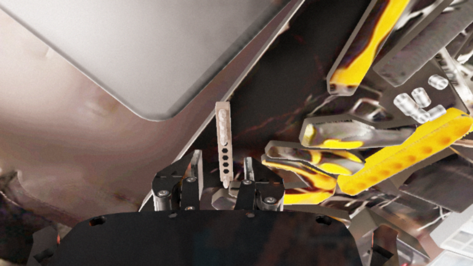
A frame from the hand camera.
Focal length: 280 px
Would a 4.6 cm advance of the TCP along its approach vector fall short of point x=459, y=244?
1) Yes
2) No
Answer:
1
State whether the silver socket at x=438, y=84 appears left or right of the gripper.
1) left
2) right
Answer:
2
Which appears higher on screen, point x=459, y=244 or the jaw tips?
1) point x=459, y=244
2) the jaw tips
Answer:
2
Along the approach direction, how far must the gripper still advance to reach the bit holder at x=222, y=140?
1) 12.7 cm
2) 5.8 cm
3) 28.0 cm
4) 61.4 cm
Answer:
2
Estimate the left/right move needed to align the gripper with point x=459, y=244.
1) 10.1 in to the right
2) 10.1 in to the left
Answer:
1
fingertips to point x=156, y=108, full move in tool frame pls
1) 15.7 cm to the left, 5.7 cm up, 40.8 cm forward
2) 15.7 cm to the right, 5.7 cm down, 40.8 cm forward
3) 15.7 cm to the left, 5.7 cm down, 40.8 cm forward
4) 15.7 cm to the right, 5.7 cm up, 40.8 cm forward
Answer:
3
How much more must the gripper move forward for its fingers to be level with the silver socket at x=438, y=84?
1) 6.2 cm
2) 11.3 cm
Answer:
1
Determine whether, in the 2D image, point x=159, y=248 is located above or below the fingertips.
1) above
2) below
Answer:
2
